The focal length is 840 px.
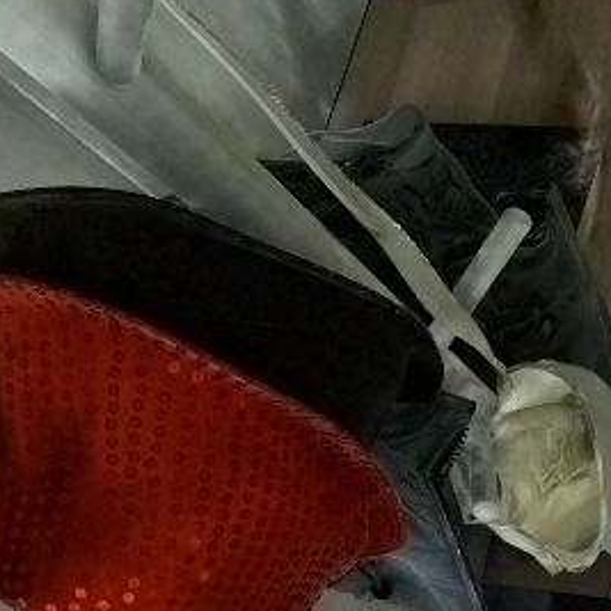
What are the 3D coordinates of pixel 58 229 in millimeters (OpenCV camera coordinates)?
(-91, -28, 309)

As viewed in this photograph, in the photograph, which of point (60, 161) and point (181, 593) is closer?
point (181, 593)

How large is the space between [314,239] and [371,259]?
0.350 meters

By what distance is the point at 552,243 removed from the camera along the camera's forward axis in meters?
0.646

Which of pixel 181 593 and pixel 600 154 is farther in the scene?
pixel 600 154

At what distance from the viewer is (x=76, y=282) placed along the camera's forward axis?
12.36 inches

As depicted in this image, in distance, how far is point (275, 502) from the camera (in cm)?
33.7

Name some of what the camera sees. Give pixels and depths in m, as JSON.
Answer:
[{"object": "white tote bag", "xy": [577, 413], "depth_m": 0.696}, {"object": "red hat", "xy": [115, 538], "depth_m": 0.314}]

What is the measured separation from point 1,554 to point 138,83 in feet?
0.617

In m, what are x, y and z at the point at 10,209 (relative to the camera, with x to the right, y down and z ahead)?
(-0.109, -0.036, 0.312)

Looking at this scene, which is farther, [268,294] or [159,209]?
[268,294]

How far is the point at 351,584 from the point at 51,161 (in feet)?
3.665

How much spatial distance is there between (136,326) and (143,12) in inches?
4.16

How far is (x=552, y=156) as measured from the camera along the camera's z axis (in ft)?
6.709

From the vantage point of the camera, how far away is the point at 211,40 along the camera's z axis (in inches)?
13.85

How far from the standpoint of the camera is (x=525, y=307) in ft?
2.055

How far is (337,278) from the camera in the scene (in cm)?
32.9

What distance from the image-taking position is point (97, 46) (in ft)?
1.005
